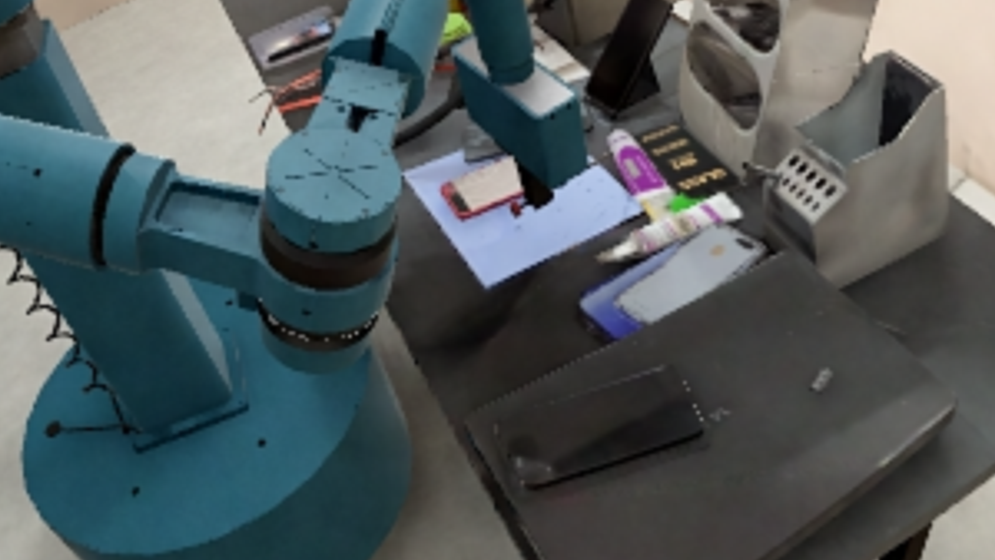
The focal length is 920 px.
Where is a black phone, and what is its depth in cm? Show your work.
Pixel: (565, 422)
Endpoints: (511, 457), (690, 397)
Apparent size = √((690 − 511)² + (457 − 397)²) = 189 px
True size ≈ 14.9 cm
Depth = focal length × true size ÷ apparent size = 920 × 14.9 ÷ 189 = 72.5 cm
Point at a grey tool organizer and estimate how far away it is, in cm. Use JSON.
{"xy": [873, 207], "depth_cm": 73.6}
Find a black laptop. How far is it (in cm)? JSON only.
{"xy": [734, 356], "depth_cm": 70.8}
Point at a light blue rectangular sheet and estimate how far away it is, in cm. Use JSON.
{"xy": [545, 240], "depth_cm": 95.3}
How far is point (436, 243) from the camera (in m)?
1.01
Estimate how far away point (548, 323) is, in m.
0.87
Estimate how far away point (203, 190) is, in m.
0.56
